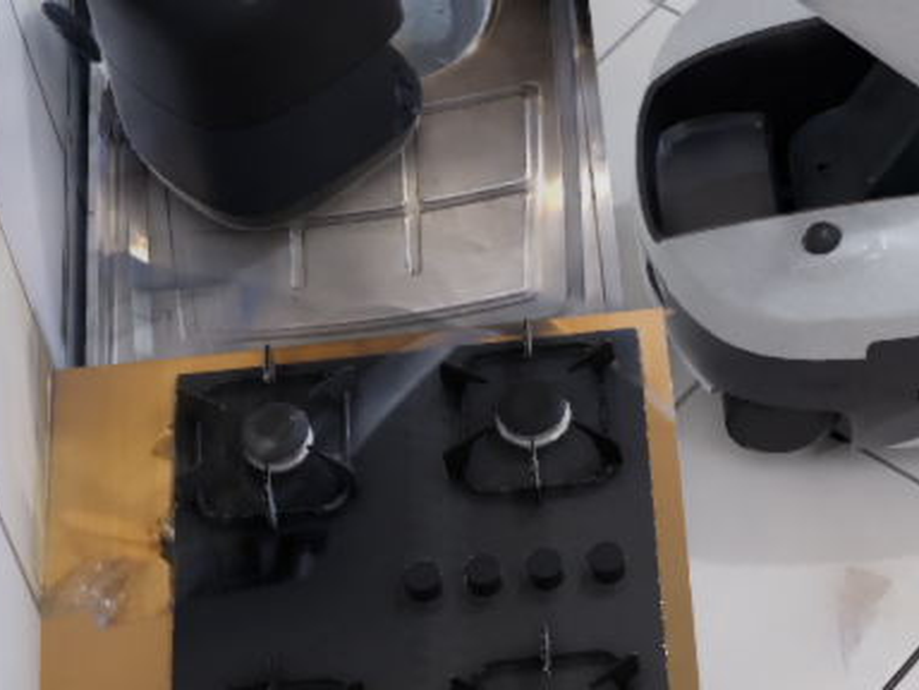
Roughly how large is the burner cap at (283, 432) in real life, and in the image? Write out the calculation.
Real size: about 6.2 cm
Endpoints: (241, 432), (308, 432)
Size in pixels = 308 - 241 = 67 px
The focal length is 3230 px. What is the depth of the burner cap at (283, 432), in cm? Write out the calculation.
Depth = focal length * real size / size in pixels = 3230 * 6.2 / 67 = 298.9 cm
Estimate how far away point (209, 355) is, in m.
3.099
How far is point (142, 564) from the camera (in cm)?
295.6
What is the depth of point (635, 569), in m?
2.882
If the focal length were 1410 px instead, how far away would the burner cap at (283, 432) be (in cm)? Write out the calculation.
Depth = focal length * real size / size in pixels = 1410 * 6.2 / 67 = 130.5 cm
